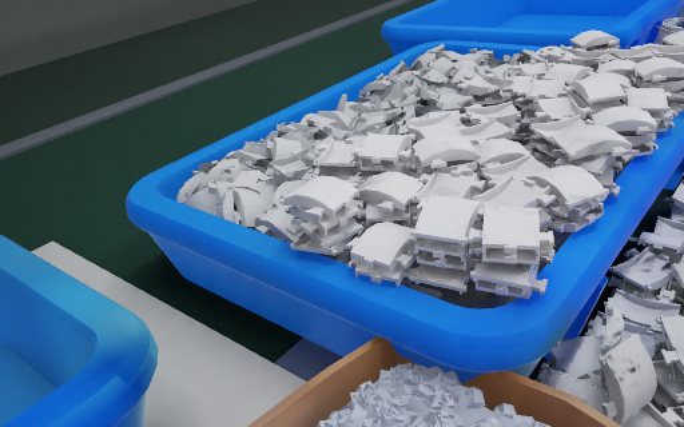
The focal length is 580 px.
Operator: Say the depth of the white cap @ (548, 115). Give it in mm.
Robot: 331
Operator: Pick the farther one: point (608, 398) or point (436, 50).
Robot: point (436, 50)
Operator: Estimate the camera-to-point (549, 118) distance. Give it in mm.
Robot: 330
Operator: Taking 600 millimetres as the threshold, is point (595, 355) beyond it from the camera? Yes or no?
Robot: No
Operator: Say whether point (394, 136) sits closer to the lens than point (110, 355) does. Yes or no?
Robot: No
